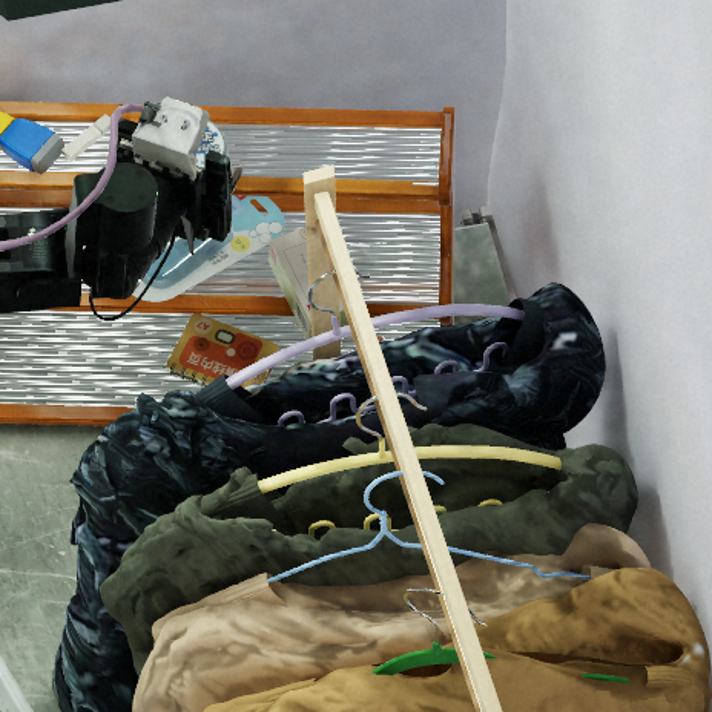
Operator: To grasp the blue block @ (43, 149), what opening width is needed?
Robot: From the image, the width of the blue block @ (43, 149) is estimated at 0.05 m.
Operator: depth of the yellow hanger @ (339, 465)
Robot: The yellow hanger @ (339, 465) has a depth from the camera of 2.67 m.
